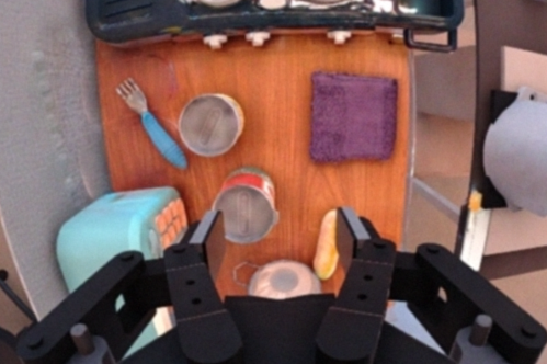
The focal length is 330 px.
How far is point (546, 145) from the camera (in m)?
0.297
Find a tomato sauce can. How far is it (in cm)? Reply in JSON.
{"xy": [235, 198], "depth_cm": 34.4}
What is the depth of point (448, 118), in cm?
93.2
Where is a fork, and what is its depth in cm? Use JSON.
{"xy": [139, 107], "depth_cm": 37.3}
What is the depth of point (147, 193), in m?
0.359
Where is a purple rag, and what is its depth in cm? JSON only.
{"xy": [340, 129], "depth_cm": 38.4}
